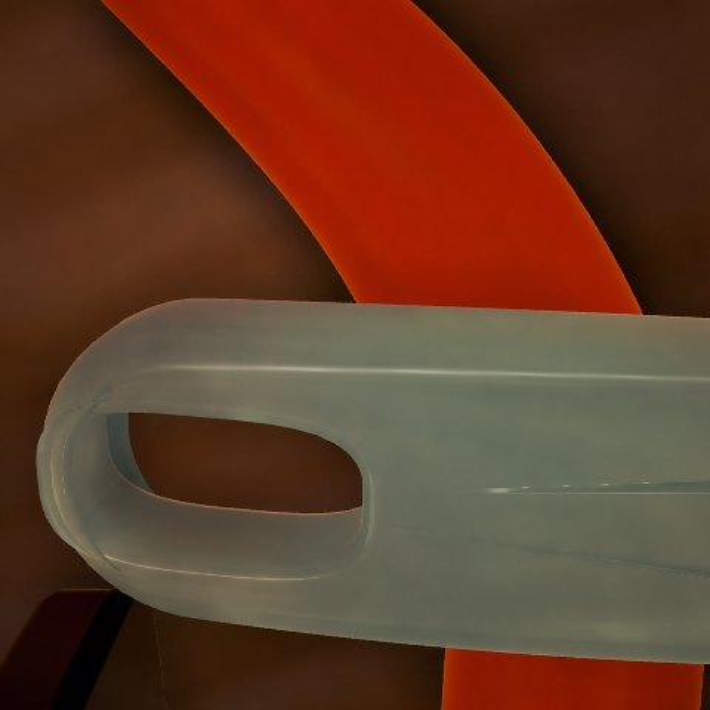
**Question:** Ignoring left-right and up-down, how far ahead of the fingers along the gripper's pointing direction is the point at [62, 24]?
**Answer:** Around 1.0 cm

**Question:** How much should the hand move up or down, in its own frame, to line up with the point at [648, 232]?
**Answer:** Up 3.3 cm

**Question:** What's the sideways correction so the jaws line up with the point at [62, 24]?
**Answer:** Left 2.8 cm

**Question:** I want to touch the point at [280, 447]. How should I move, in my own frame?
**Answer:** Left 1.5 cm, up 1.5 cm, forward 0.9 cm

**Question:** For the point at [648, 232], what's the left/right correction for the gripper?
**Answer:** Right 1.3 cm

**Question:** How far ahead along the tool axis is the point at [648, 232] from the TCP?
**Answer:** Around 0.9 cm

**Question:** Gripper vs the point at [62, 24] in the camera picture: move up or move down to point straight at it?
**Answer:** Up

